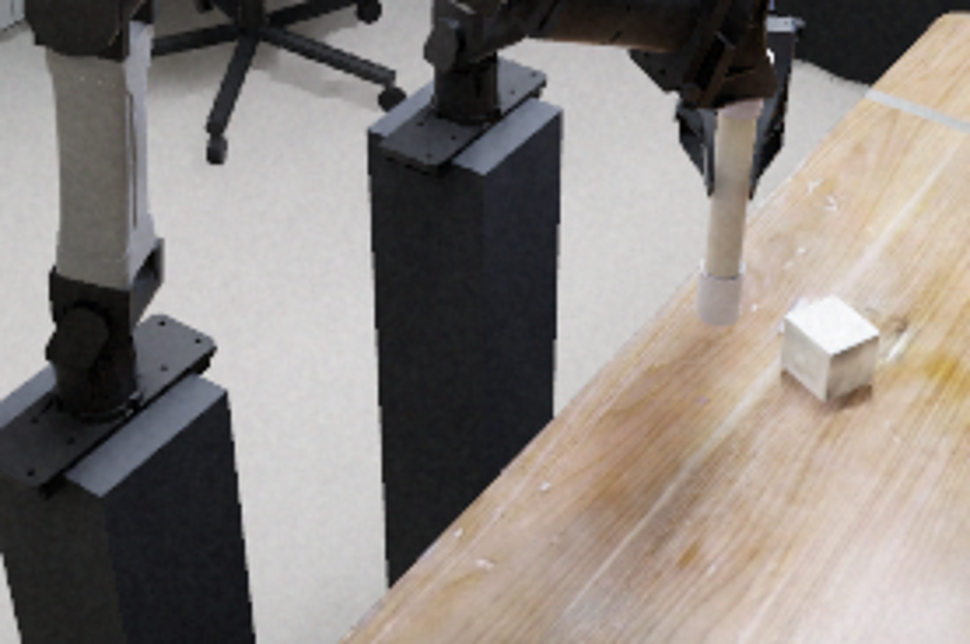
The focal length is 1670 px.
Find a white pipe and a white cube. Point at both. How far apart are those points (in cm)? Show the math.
White pipe: at (716, 267), depth ≈ 120.2 cm
White cube: at (824, 348), depth ≈ 127.7 cm
Difference in the image plane ≈ 11.7 cm
Depth difference = 127.7 − 120.2 = 7.5 cm
Distance = √(difference in the image plane² + depth difference²) = √(11.7² + 7.5²) = 13.9 cm
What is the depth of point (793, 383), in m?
1.317
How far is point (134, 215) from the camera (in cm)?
117.8
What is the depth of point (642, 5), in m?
1.012
